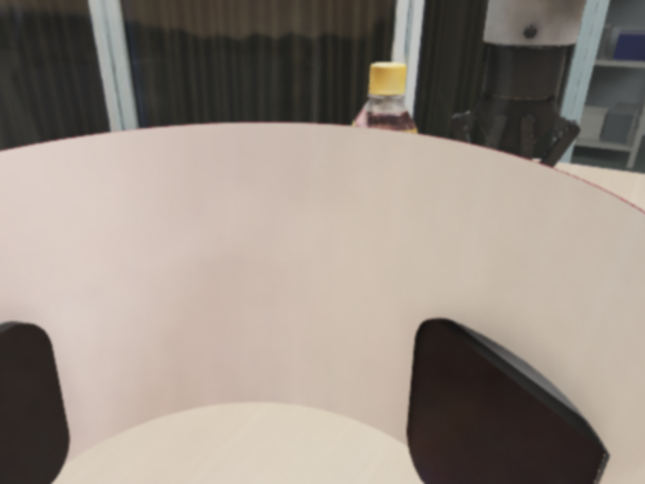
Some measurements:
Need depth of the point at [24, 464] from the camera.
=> 0.059 m
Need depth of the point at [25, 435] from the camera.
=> 0.059 m
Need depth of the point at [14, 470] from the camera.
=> 0.058 m
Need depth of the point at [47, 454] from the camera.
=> 0.063 m
